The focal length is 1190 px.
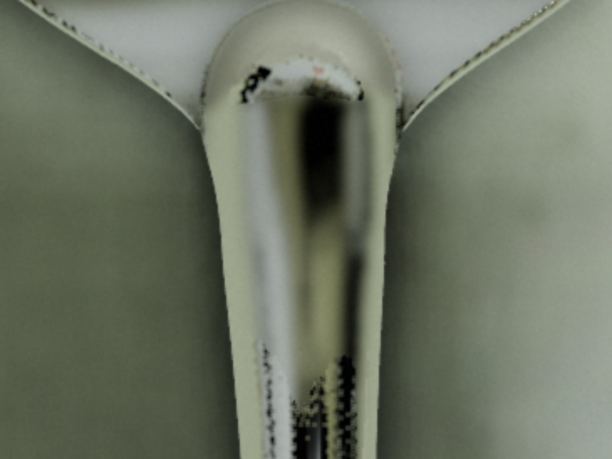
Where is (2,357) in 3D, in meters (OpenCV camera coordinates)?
(-0.030, 0.013, 0.121)

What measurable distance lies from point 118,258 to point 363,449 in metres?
0.031

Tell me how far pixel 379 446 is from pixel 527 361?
17 millimetres

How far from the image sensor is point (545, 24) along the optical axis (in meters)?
0.116

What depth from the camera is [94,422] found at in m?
0.121

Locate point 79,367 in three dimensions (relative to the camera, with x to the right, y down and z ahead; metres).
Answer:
(-0.022, 0.014, 0.120)

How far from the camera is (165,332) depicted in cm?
12.0

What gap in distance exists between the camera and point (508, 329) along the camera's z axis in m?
0.119

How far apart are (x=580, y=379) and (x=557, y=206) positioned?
1.8cm

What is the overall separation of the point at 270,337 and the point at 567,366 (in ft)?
0.106

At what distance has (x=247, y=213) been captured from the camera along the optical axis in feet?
0.347

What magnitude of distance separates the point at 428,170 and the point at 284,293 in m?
0.022

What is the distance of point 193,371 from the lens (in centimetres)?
12.0

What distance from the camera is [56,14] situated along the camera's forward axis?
112 mm

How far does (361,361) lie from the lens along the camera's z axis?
108 millimetres

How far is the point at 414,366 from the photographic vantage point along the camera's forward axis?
0.392 ft

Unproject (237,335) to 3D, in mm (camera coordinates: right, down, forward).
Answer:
(-6, 10, 109)
